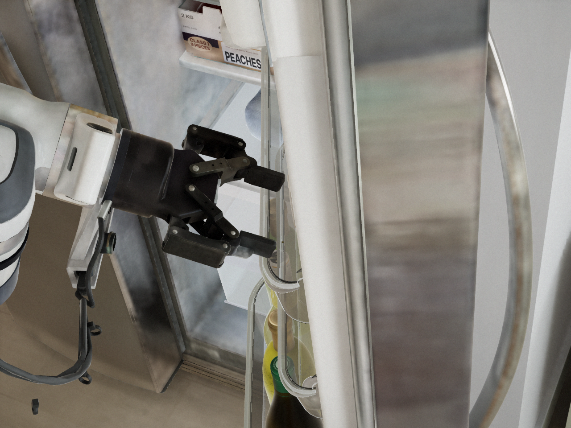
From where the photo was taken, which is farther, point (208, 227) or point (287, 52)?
point (208, 227)

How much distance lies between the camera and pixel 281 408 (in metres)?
1.315

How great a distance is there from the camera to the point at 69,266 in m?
1.022

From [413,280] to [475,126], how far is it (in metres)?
0.189

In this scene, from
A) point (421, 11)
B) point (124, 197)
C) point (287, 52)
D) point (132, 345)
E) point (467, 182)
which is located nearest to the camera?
point (421, 11)

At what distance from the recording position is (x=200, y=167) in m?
1.035

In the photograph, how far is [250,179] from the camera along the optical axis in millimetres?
1077

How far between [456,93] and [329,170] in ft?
0.482

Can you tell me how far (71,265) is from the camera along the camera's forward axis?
3.353 ft

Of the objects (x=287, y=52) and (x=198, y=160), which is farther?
(x=198, y=160)

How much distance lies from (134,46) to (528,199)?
97.9cm

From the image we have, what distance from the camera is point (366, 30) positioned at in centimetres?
75.4

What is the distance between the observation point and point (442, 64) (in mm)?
777

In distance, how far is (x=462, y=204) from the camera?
35.00 inches

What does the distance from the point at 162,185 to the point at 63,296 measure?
47.59 inches

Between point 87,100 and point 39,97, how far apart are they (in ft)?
0.261

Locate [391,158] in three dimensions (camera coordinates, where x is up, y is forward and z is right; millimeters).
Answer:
(43, 848, 82)

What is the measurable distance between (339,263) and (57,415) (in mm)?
1491

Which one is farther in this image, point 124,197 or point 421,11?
point 124,197

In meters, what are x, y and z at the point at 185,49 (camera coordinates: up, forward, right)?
(0.285, 1.902, -0.173)

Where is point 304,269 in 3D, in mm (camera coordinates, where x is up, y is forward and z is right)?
(-51, 1005, 17)

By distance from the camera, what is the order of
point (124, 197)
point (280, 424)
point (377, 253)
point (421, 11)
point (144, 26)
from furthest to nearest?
point (144, 26), point (280, 424), point (124, 197), point (377, 253), point (421, 11)

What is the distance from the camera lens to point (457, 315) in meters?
1.002
